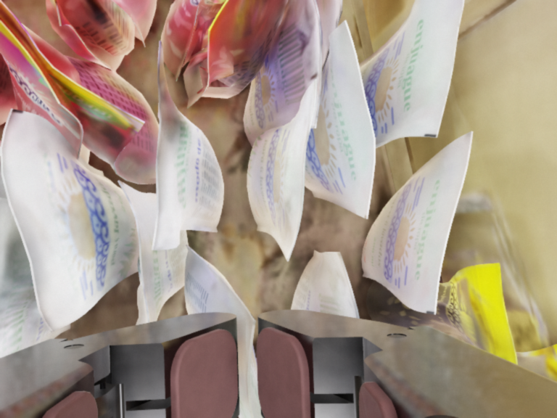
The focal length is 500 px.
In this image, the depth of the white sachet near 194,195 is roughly 30.0 centimeters.
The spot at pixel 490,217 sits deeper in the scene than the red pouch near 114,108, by 12.5 centimeters.
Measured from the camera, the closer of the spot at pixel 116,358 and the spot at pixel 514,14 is the spot at pixel 116,358.
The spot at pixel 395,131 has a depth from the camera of 31.8 centimeters.
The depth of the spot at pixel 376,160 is 45.7 centimeters.
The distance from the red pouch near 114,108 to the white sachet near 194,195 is 8.3 centimeters.
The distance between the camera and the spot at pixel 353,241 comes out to 45.0 centimeters.
